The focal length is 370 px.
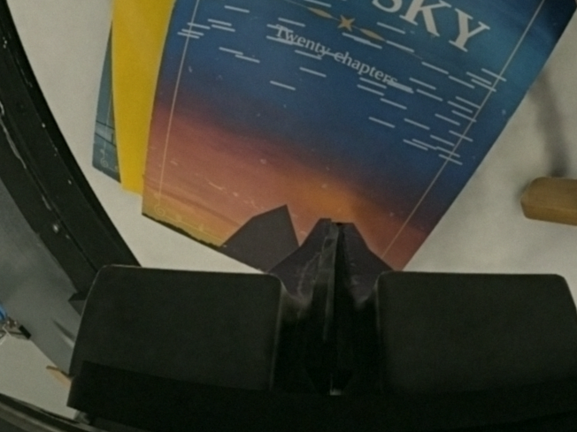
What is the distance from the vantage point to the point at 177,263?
1.028 feet

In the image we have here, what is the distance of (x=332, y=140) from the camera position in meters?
0.150

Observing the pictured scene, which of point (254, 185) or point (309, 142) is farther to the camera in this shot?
point (254, 185)

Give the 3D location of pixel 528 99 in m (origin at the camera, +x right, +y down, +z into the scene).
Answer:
(0.128, -0.064, 0.160)

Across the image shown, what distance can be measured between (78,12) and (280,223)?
20.7 centimetres

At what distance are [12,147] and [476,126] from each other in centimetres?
39.2

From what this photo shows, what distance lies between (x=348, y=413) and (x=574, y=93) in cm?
21.1

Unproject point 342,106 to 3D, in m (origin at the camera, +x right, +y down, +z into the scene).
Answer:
(0.021, -0.044, 0.140)

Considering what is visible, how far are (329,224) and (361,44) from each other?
6.9cm

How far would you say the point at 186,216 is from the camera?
0.198m

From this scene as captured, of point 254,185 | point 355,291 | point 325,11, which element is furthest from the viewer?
point 254,185

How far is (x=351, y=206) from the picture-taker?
0.544 feet

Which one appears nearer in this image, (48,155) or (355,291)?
(355,291)

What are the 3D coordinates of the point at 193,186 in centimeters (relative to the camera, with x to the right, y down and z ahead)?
(-4.9, -1.5, 18.5)

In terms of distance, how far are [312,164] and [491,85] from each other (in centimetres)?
8.2

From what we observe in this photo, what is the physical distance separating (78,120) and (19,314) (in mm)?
532

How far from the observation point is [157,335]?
0.031 meters

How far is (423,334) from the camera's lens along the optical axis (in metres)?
0.029

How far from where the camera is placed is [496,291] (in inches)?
1.21

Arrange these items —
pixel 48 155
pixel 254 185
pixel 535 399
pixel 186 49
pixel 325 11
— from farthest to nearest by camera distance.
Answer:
pixel 48 155
pixel 254 185
pixel 186 49
pixel 325 11
pixel 535 399

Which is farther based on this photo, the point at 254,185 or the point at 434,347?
the point at 254,185

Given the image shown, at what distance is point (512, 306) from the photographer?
0.030 m

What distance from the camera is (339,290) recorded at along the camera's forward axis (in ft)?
0.280
